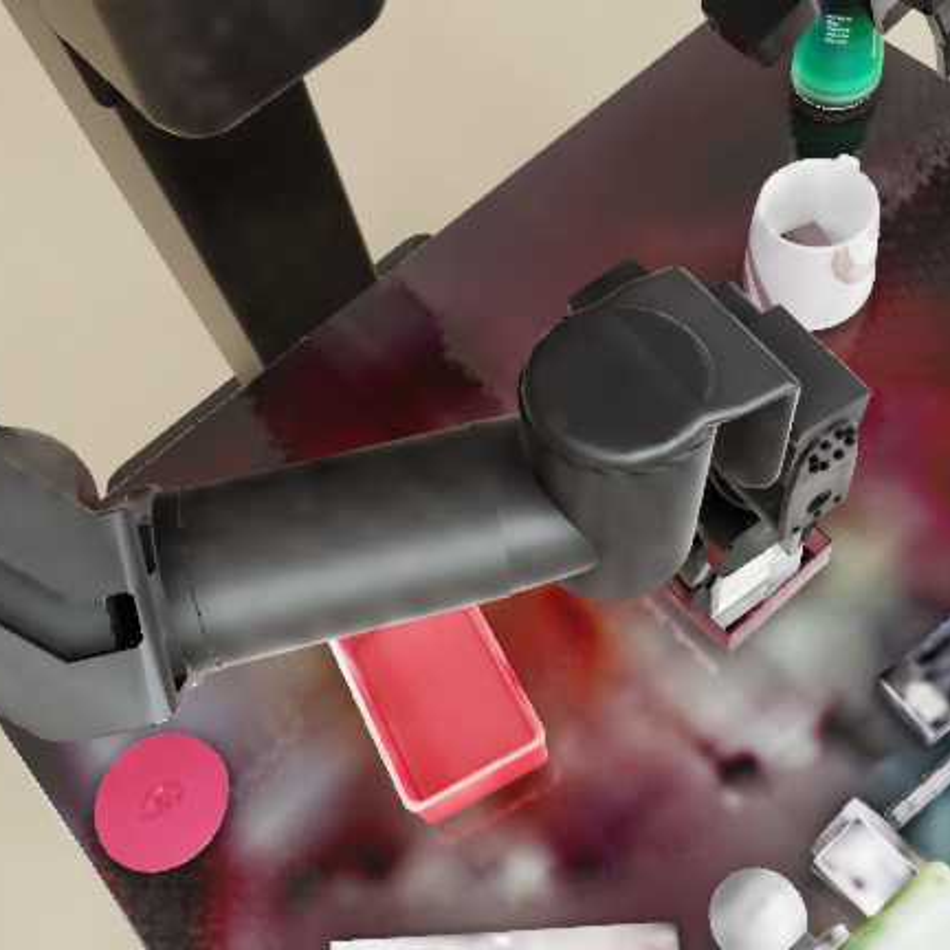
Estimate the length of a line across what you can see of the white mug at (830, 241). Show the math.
True size ≈ 8.9 cm
Edge pixels: (750, 234), (877, 246)
Size in pixels = sqrt((877 - 750)^2 + (246 - 234)^2) = 128 px
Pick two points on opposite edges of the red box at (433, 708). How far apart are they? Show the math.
True size ≈ 9.4 cm
Edge pixels: (373, 736), (512, 672)
Size in pixels = sqrt((512 - 373)^2 + (736 - 672)^2) = 153 px
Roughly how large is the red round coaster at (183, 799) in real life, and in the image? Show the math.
True size ≈ 8.9 cm
Edge pixels: (161, 734), (161, 870)
Size in pixels = 870 - 734 = 136 px
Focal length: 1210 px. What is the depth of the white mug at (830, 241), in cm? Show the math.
Distance from the camera = focal length * true size / size in pixels = 1210 * 8.9 / 128 = 84.1 cm
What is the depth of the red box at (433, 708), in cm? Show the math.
Distance from the camera = focal length * true size / size in pixels = 1210 * 9.4 / 153 = 74.3 cm
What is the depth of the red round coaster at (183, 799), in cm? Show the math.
Distance from the camera = focal length * true size / size in pixels = 1210 * 8.9 / 136 = 79.2 cm
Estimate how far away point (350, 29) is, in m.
0.734
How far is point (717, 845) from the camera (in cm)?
74.4
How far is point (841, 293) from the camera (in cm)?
87.2
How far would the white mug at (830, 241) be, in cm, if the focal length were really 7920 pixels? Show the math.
Distance from the camera = focal length * true size / size in pixels = 7920 * 8.9 / 128 = 550.7 cm
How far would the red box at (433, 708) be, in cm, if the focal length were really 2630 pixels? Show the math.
Distance from the camera = focal length * true size / size in pixels = 2630 * 9.4 / 153 = 161.6 cm
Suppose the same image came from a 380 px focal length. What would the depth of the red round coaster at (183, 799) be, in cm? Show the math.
Distance from the camera = focal length * true size / size in pixels = 380 * 8.9 / 136 = 24.9 cm
